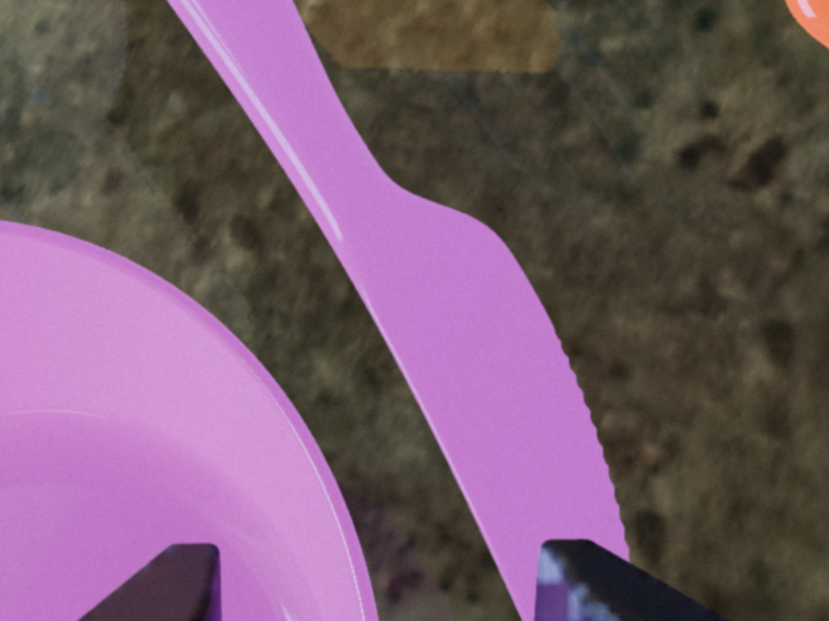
Q1. Please say if the purple knife at (x=454, y=279) is on the left or right of the tool.
A1. Right, as far as I can tell.

Q2. Is the purple knife at (x=454, y=279) beyond where the jaws end up after a 7 inches advance along their pointing direction? Answer yes or no.
A2. No

